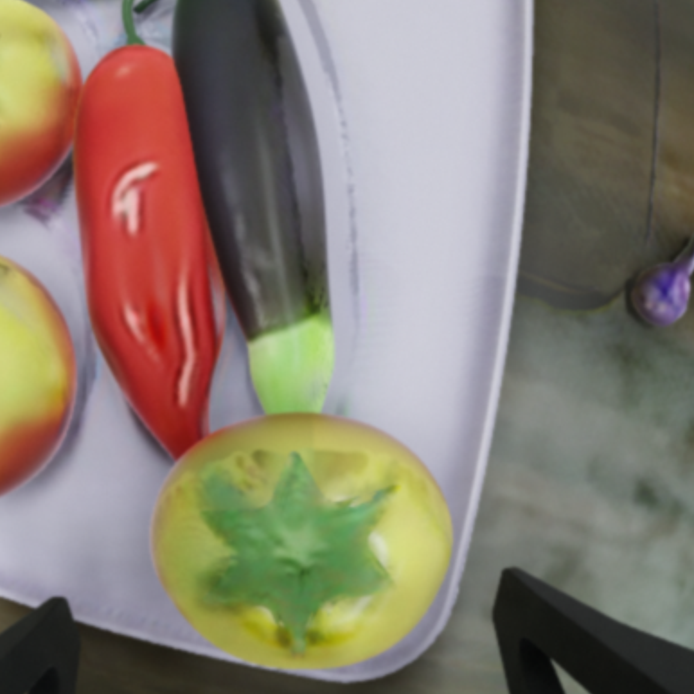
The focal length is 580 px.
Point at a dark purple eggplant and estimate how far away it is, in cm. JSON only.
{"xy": [283, 168], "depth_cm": 14.3}
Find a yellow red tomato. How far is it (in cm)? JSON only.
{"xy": [367, 524], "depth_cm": 11.6}
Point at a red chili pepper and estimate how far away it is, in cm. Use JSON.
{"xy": [175, 326], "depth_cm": 14.4}
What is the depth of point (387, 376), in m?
0.174
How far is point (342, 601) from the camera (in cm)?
11.7
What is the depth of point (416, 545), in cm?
11.9
